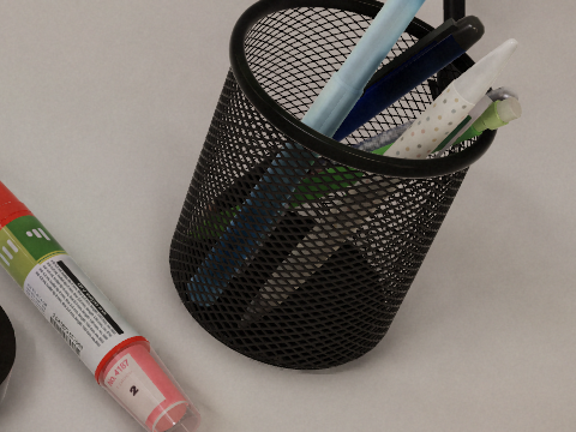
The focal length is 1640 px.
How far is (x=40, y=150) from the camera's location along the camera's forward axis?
2.010 feet

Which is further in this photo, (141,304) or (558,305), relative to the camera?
(558,305)

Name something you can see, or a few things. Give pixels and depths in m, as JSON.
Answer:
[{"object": "black mesh pen holder", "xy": [334, 335], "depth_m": 0.555}, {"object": "light blue pen", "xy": [382, 37], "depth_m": 0.521}, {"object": "white pen", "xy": [475, 81], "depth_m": 0.498}, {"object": "red marker", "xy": [64, 285], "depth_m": 0.537}]

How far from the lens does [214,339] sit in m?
0.567

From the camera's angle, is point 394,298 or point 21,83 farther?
point 21,83

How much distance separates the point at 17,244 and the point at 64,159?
0.073m

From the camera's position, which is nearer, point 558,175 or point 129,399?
point 129,399

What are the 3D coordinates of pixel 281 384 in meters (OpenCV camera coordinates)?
(-0.002, 0.058, 0.561)

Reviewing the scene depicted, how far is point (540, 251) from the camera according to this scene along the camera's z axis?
0.658m

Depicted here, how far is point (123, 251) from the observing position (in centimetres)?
58.6

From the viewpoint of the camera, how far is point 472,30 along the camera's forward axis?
21.35 inches

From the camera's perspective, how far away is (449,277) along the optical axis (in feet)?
2.064

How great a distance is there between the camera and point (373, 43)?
522mm

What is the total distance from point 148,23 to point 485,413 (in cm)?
22.8

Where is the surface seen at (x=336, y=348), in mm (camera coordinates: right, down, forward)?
(17, 47, 577)

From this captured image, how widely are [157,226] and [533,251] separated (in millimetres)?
157

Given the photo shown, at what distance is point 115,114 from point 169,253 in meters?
0.084

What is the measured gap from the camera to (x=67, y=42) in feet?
2.186
